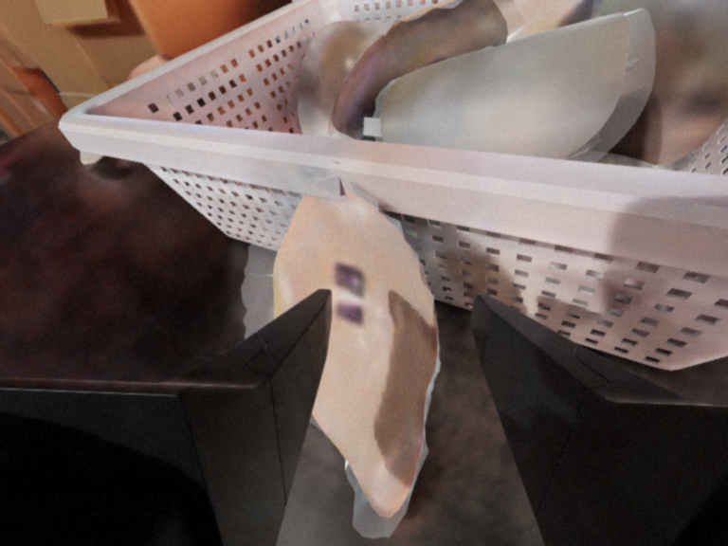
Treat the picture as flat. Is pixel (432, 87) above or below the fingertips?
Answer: above
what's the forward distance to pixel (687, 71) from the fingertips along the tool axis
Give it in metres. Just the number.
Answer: 0.183
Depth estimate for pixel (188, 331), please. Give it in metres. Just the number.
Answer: 0.239
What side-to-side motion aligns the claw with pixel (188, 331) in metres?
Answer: 0.138 left
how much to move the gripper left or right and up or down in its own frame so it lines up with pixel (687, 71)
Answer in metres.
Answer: 0.204 right and 0.079 up
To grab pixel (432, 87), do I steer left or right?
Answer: right
